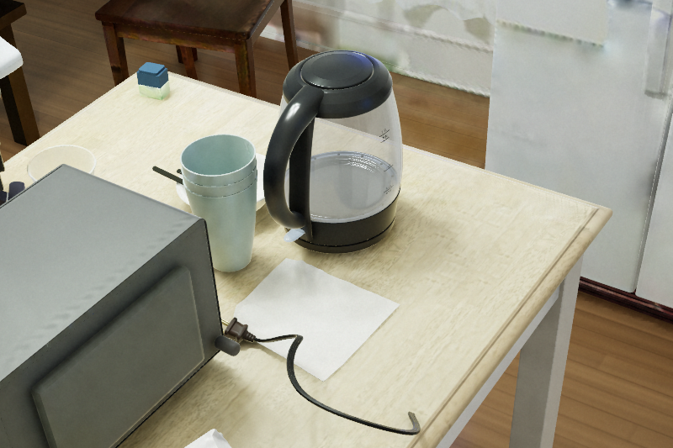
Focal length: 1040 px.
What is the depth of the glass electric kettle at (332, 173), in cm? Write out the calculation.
Actual span ≈ 23.7 cm
Endpoints: (326, 245), (343, 49)
Span in pixels = sqrt((343 - 326)^2 + (245 - 49)^2) = 197 px
Depth = focal length * actual span / span in pixels = 1040 * 23.7 / 197 = 125.1 cm
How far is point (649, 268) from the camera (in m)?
2.266
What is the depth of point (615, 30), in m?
1.996
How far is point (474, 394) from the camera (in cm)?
112.3
